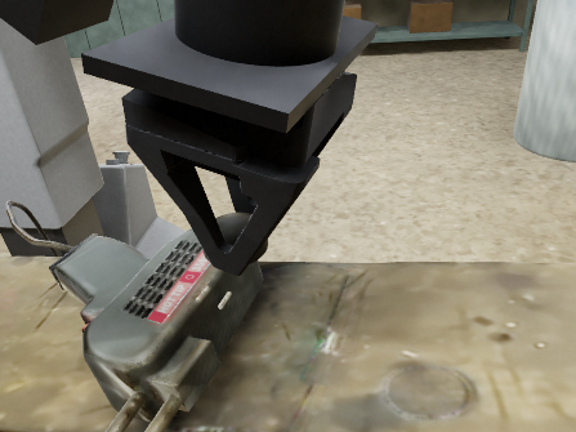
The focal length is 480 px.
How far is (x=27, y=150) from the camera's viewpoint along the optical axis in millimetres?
699

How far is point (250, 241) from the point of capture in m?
0.19

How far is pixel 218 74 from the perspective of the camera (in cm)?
13.7

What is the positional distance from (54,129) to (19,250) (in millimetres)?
246

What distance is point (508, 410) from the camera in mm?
241

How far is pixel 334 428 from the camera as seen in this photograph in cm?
24.0

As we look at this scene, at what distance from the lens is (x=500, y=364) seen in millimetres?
265

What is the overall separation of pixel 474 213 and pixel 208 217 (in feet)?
6.31

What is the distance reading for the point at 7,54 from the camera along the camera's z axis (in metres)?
0.64

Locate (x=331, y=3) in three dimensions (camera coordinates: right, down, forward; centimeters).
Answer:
(1.3, -6.5, 14.5)

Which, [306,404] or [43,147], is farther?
[43,147]

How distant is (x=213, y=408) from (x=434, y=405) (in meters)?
0.12

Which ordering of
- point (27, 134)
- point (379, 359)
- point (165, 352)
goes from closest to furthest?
point (165, 352) < point (379, 359) < point (27, 134)

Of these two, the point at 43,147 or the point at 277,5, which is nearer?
the point at 277,5

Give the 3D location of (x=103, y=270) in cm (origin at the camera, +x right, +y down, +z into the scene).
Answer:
(-12.3, 3.6, 32.0)

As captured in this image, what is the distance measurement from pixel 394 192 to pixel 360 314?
188.7 centimetres

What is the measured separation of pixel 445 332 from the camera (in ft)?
0.94
